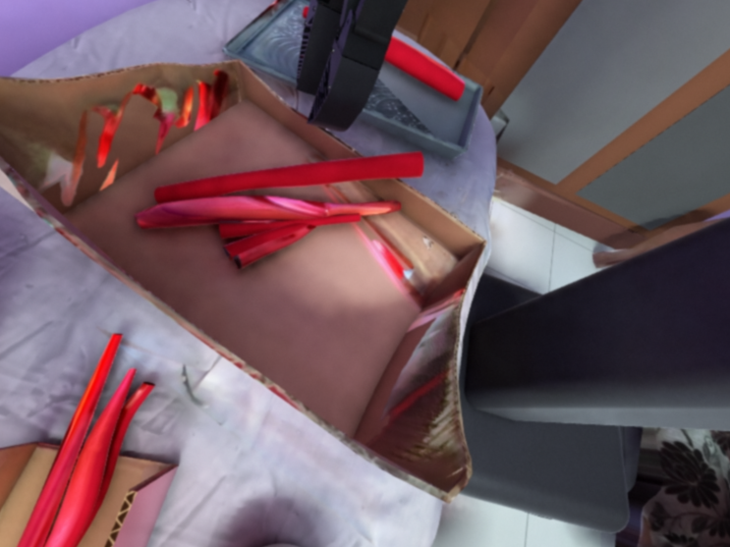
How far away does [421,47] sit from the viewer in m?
0.52

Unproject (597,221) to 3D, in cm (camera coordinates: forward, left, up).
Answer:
(118.2, -88.3, 19.7)

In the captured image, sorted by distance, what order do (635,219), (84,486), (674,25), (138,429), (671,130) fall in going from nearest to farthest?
(84,486) → (138,429) → (674,25) → (671,130) → (635,219)

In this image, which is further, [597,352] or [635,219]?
[635,219]

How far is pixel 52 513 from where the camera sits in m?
0.19

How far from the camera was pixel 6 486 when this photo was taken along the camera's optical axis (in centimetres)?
18.5

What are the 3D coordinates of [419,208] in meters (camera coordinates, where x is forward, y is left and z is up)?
(0.346, -0.060, 0.072)

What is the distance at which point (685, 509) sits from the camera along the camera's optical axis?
2.160ft

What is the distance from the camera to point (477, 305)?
694 mm

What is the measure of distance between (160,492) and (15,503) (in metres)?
0.09

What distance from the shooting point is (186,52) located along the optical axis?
37.5cm

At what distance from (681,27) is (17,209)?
3.870 ft

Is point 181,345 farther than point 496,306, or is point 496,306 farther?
point 496,306

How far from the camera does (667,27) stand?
69.3 centimetres

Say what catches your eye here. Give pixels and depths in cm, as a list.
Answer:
- long red tube (398,161): 31.1 cm

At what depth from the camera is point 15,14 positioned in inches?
11.99

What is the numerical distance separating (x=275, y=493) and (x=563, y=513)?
63.1cm

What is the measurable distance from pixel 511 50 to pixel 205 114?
33.05 inches
